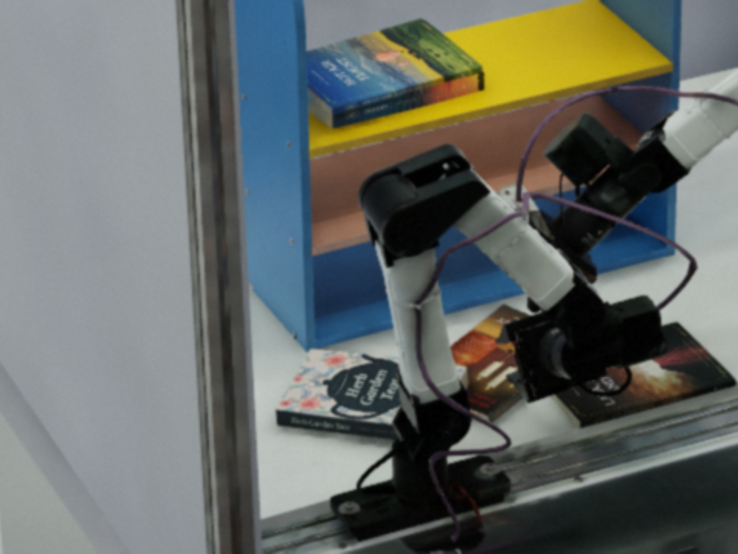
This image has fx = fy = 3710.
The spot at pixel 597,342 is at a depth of 415 cm.
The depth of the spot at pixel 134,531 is 424 cm.
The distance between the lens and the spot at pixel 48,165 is 423 cm.
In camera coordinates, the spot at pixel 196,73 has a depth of 352 cm.
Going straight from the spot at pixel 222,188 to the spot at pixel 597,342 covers 69 cm.
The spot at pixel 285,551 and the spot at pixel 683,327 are 67 cm apart.
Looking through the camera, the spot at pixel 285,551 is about 417 cm away.
